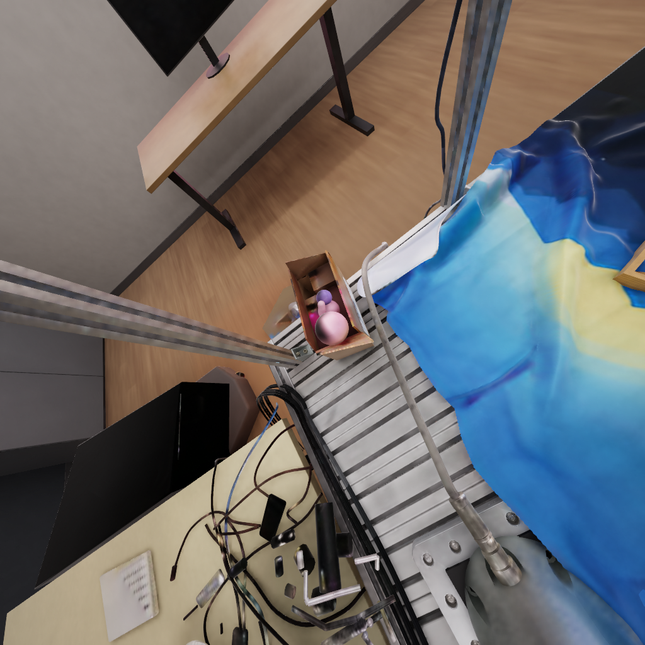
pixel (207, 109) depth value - 1.24 metres
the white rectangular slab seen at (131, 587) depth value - 0.53 metres
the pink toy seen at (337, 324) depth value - 0.31 metres
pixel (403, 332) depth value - 0.42 metres
